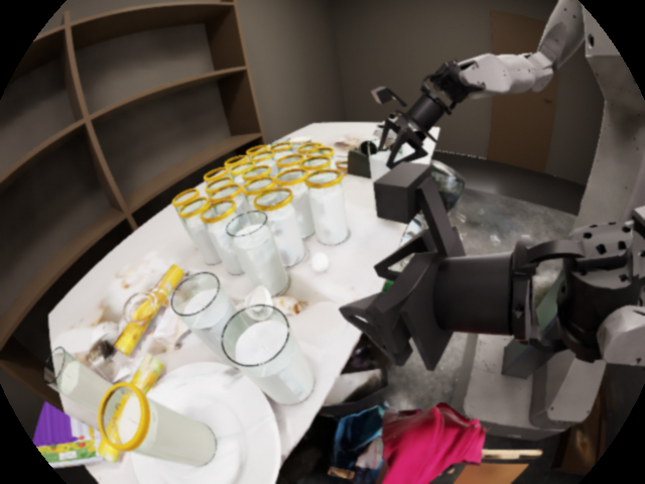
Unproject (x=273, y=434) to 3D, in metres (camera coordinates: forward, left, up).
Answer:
(0.212, 0.056, -0.218)

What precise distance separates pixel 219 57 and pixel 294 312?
5.970 ft

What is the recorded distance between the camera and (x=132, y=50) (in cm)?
80.2

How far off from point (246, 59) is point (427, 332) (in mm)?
1757

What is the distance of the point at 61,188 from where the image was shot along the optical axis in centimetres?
72.5

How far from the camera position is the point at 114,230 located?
1.079m

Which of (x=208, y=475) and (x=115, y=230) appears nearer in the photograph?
(x=208, y=475)

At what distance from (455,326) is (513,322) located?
0.146 feet

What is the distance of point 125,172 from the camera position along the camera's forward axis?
1.070m

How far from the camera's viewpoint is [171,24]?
0.892 metres

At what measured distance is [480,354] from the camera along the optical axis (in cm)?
70.2

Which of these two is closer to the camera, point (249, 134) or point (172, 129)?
point (172, 129)

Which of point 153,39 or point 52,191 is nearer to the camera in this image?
point 52,191

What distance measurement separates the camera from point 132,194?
1.094 meters

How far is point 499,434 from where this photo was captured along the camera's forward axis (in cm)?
53.4

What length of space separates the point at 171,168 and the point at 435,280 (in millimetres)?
1622

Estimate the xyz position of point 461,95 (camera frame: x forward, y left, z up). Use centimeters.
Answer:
(34.0, -25.6, 27.1)
